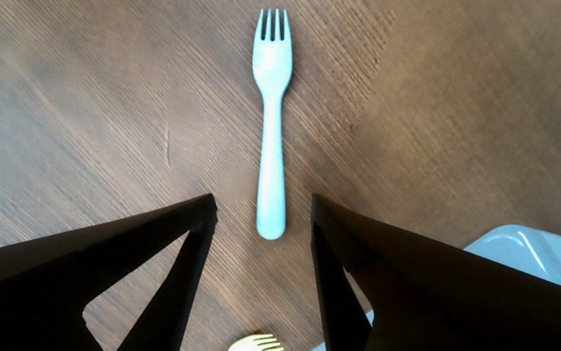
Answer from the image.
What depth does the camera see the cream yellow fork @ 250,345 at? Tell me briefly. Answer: 0.17 m from the camera.
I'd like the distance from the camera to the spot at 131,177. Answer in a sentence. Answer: The spot at 131,177 sits about 0.15 m away.
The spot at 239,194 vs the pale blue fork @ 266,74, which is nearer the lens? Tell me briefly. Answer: Should be the pale blue fork @ 266,74.
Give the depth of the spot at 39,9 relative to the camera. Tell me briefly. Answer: 0.13 m.
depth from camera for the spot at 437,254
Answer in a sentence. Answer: I'd estimate 0.03 m.
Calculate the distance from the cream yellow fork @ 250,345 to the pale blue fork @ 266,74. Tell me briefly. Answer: Somewhere around 0.21 m.
